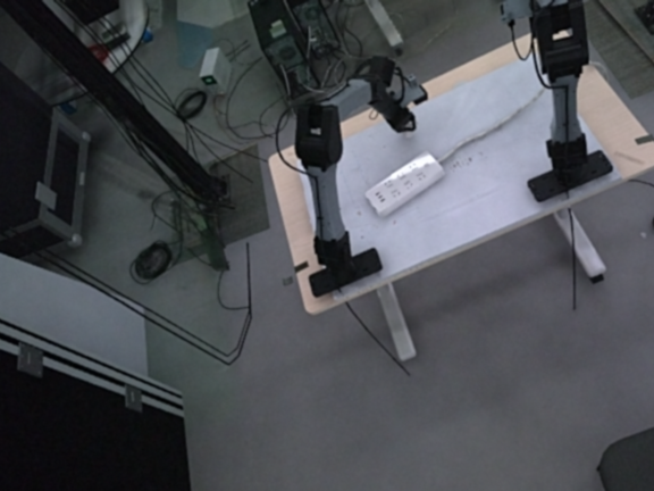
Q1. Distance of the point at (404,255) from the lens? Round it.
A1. ~5 feet

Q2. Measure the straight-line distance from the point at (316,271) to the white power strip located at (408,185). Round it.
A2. ~1 foot

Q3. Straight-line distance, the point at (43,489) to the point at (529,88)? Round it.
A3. ~6 feet

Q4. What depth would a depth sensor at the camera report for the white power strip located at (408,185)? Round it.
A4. ~5 feet

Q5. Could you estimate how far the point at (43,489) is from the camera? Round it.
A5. ~5 feet

